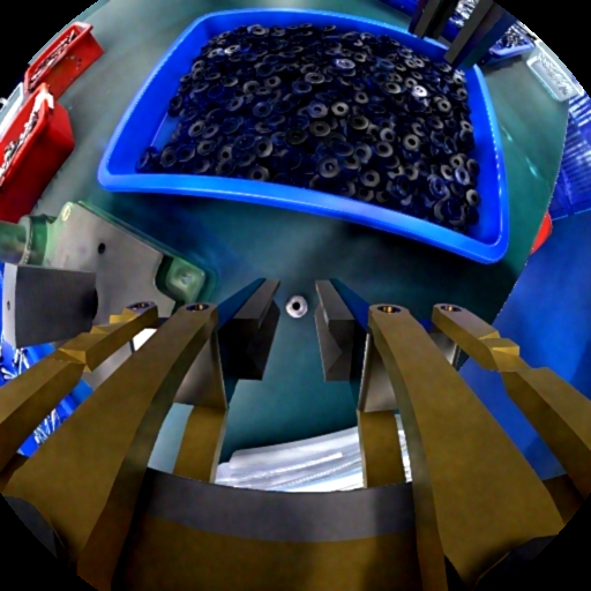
Of the grey metal block at column 64, row 291 and pixel column 142, row 328, the more remote from the camera is the grey metal block at column 64, row 291.
The depth of pixel column 403, row 303 is sixteen centimetres.
Of the loose ring at column 300, row 301 and pixel column 143, row 373, the more distant from the viewpoint is the loose ring at column 300, row 301.
Pixel column 43, row 352 is at a depth of fourteen centimetres.
The distance of the grey metal block at column 64, row 291 from the loose ring at column 300, row 301 is about fifteen centimetres.
The image puts pixel column 348, row 102 at a depth of fourteen centimetres.
